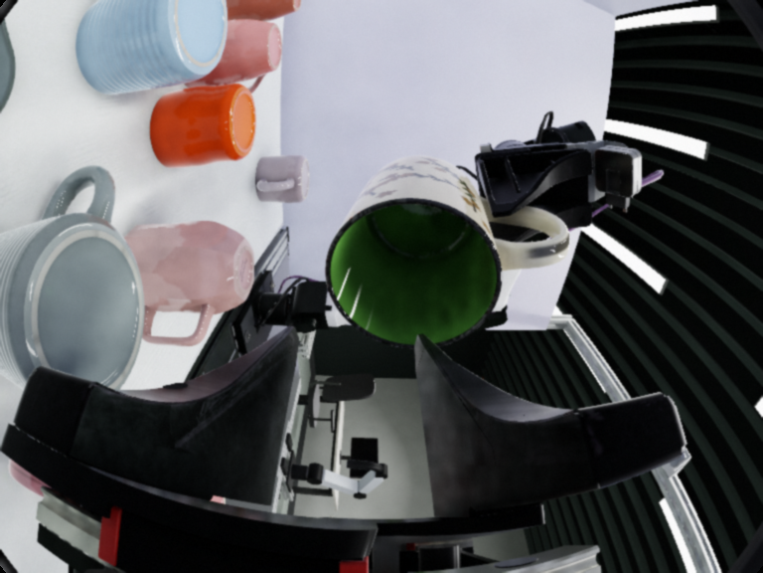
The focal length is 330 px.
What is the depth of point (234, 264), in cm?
23.7
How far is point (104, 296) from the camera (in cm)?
12.4
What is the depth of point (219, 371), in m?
0.086
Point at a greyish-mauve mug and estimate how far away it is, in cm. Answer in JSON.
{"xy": [287, 186], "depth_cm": 54.0}
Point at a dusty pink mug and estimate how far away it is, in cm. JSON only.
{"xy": [224, 272], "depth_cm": 23.2}
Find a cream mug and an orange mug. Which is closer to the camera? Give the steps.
Cream mug: pixel (410, 284), depth ≈ 26.4 cm
Orange mug: pixel (216, 121), depth ≈ 23.8 cm
Comparison: 23.8 < 26.4
Answer: orange mug
